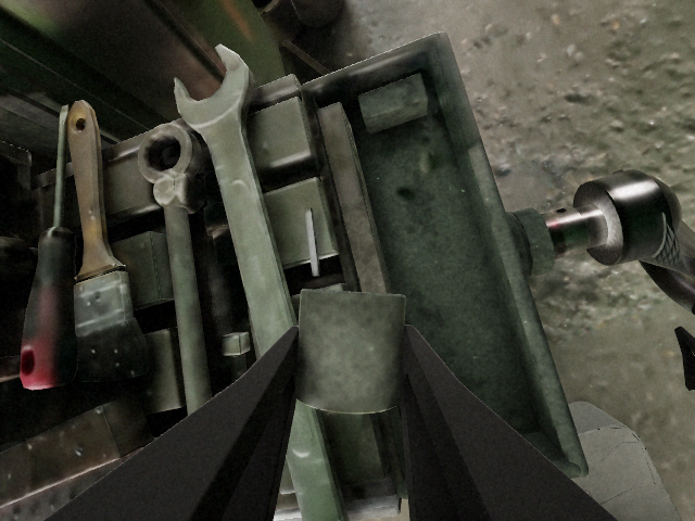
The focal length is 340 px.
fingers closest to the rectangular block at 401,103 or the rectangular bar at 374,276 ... The rectangular bar.
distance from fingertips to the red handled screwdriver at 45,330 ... 19.2 cm.
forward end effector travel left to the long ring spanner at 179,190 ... 10.7 cm.
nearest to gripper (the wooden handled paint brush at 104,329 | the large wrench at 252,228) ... The large wrench.
